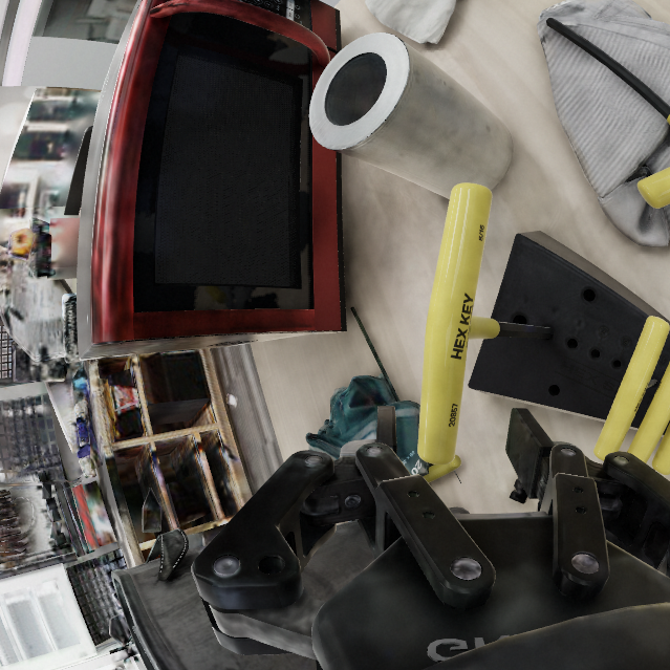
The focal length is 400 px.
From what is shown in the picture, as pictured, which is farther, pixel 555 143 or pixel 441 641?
pixel 555 143

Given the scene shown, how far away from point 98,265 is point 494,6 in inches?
18.34

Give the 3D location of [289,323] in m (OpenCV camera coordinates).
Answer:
(-0.044, -0.012, 0.389)

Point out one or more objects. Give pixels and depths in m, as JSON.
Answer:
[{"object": "cream white cloth", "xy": [426, 4], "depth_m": 0.351}, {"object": "microwave", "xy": [262, 209], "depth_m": 0.381}, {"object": "grey cylinder", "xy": [390, 96], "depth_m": 0.230}]

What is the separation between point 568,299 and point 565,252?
1.74 inches

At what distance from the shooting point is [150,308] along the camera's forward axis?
306mm

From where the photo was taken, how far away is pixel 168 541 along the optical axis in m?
0.329

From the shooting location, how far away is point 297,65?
16.23 inches

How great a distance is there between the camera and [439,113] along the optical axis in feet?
0.813

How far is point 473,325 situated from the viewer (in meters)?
0.170

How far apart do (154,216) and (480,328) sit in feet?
0.911

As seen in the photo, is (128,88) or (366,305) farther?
(366,305)

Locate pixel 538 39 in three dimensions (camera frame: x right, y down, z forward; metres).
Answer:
(0.184, -0.304, 0.286)

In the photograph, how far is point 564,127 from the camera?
26.7 cm

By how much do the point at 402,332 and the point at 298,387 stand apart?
0.202 metres

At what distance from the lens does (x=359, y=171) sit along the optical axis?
1.533 ft

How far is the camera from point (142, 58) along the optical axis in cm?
29.3

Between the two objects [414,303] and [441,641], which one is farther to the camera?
[414,303]
